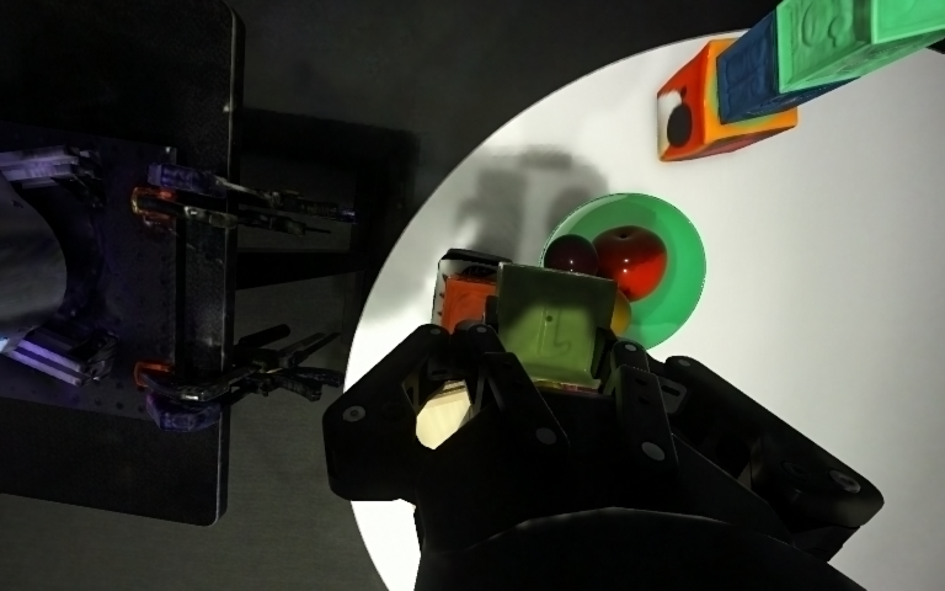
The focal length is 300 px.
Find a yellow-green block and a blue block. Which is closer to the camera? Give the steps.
Yellow-green block: at (554, 331), depth ~ 14.4 cm
Blue block: at (746, 62), depth ~ 23.0 cm
Compare the depths: 14.4 < 23.0
Answer: yellow-green block
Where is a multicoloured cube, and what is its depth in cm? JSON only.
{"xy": [681, 122], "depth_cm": 29.5}
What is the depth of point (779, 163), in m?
0.34
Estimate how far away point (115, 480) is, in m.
0.38
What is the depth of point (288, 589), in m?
1.36
